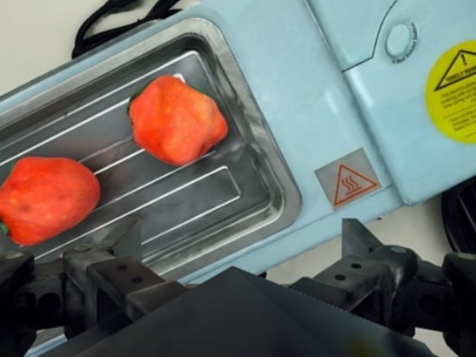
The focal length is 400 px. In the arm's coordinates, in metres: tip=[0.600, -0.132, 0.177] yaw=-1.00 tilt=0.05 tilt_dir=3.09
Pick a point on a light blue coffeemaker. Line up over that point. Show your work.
Light blue coffeemaker: at (375, 37)
Where the gripper would land: (248, 186)
Gap right in the picture ≈ 0.079 m
Gap up in the picture ≈ 0.098 m
Picture right, in the arm's axes = (cos(yaw), sin(yaw)) = (cos(-1.00), sin(-1.00)) = (0.540, -0.841)
Picture up, in the arm's axes = (-sin(yaw), cos(yaw)) = (0.841, 0.540)
Move = gap right * picture right + gap up * picture up = 0.079 * (0.540, -0.841) + 0.098 * (0.841, 0.540) = (0.125, -0.014) m
Target = tip + move = (0.600, -0.132) + (0.125, -0.014) = (0.725, -0.146) m
Distance to move = sqrt(0.125^2 + (-0.014)^2) = 0.126 m
Lined up before moving (within 0.02 m)? 0.126 >= 0.02, so no
